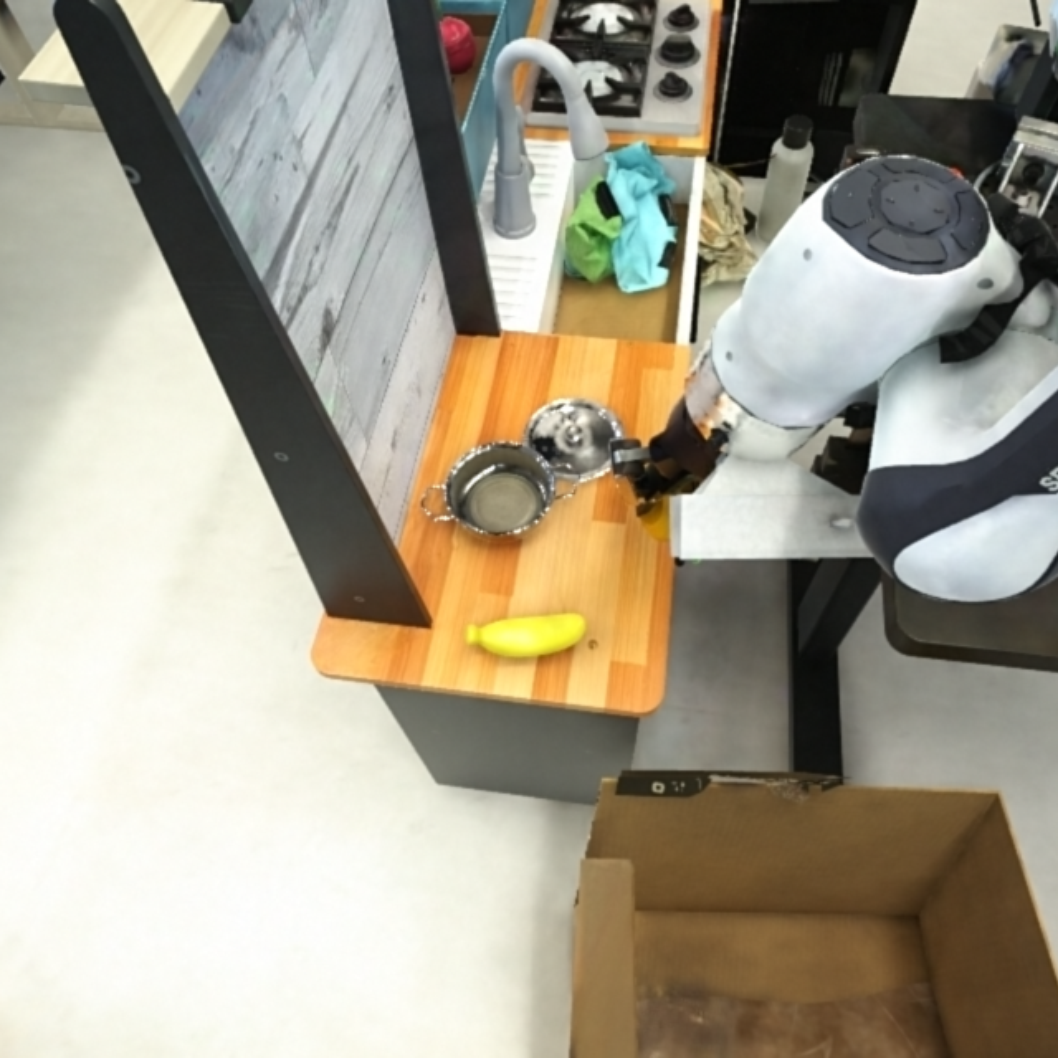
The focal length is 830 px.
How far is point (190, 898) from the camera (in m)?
1.14
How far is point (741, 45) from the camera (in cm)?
165.0
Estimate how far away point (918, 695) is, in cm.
125.0
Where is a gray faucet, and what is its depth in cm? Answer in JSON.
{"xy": [589, 139], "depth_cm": 80.7}
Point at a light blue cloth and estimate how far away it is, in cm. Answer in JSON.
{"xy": [652, 235], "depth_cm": 104.1}
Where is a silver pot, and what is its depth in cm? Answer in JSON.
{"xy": [505, 503], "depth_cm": 76.7}
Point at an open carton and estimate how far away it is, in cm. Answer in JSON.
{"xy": [881, 880], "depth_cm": 100.0}
